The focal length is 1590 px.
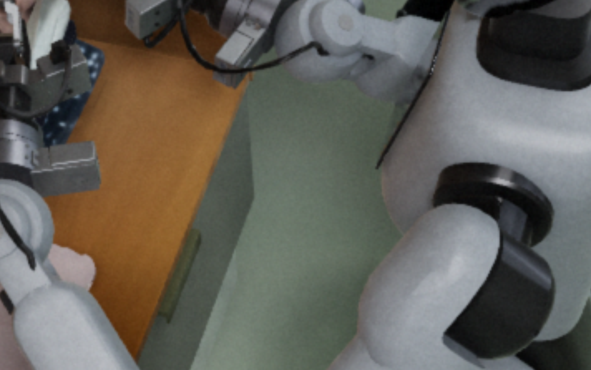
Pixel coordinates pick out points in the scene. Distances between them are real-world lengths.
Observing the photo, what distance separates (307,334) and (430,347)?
1.241m

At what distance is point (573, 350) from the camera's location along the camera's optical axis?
5.574 feet

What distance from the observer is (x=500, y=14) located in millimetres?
1314

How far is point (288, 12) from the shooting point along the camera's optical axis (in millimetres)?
1676

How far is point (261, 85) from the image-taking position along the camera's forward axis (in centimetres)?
283.0

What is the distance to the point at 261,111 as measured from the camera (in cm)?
279.4

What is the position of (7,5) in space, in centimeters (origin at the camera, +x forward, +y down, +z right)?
(148.9, -17.0, -27.3)

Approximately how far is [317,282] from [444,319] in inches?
51.29

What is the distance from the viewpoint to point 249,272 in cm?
259.4

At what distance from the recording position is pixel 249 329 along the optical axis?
2531mm

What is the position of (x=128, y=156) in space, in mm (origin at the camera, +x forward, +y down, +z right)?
(2054, -37, -217)

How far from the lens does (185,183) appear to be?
6.648 ft

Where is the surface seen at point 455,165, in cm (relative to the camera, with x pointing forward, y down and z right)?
(135.2, -1.7, 13.6)

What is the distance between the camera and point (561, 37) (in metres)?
1.314
